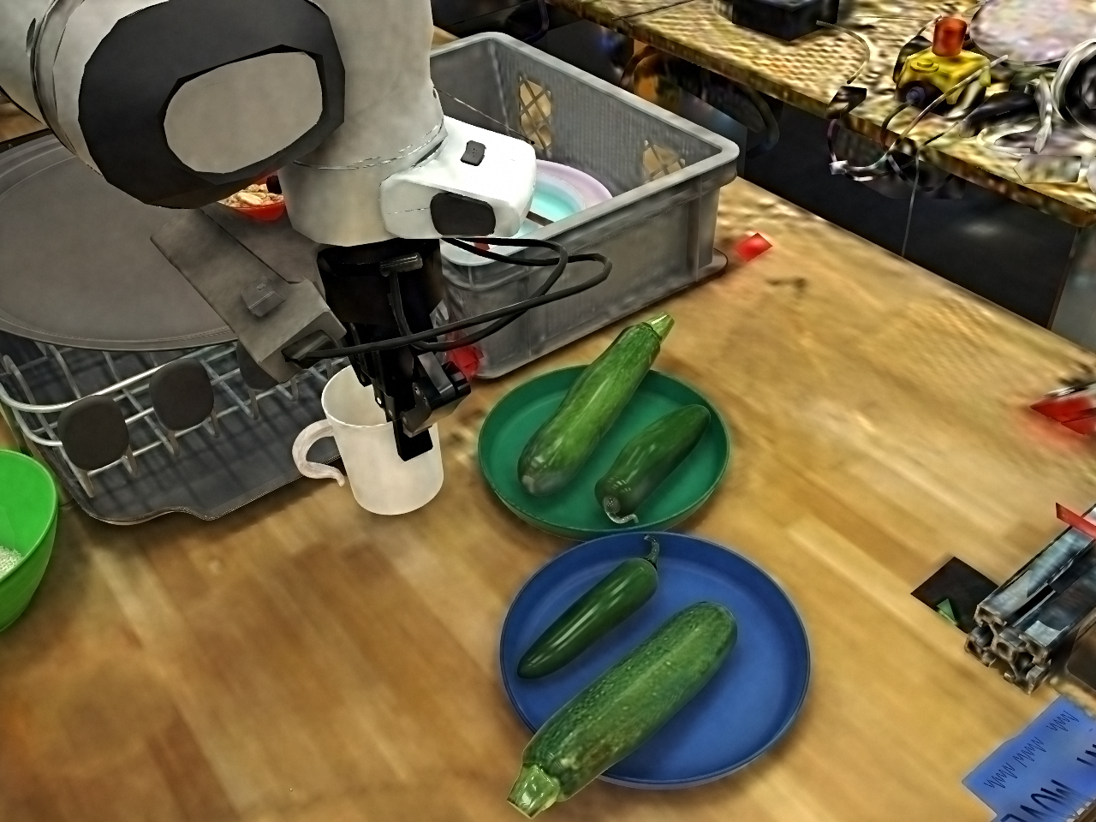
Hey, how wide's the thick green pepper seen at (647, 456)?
1.5 inches

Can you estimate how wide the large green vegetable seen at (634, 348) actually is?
1.7 inches

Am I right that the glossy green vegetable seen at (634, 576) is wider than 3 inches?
no

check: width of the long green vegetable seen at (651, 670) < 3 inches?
yes

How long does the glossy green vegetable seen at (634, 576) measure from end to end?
4.6 inches

